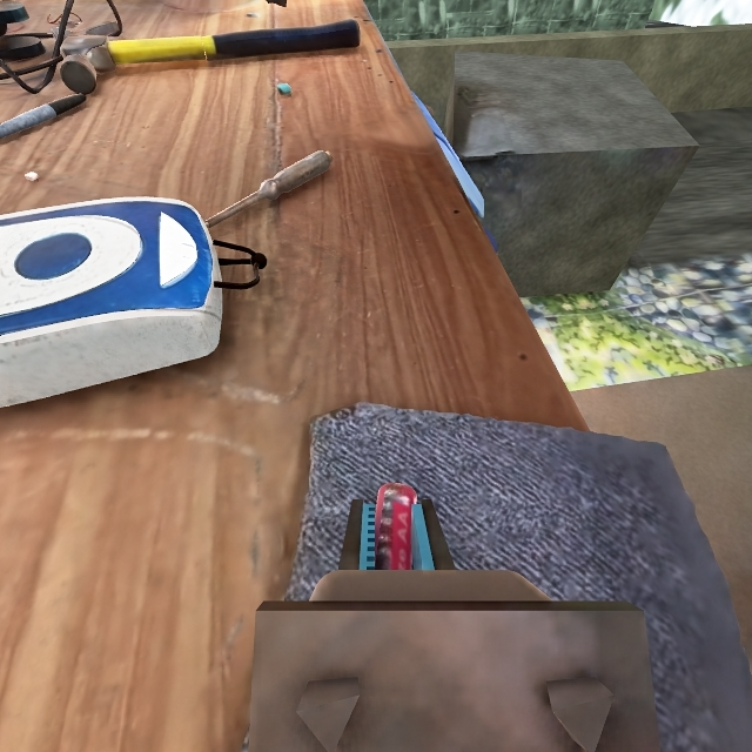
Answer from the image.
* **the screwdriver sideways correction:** left 58 millimeters
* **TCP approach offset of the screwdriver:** 213 millimeters
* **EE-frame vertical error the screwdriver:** up 157 millimeters
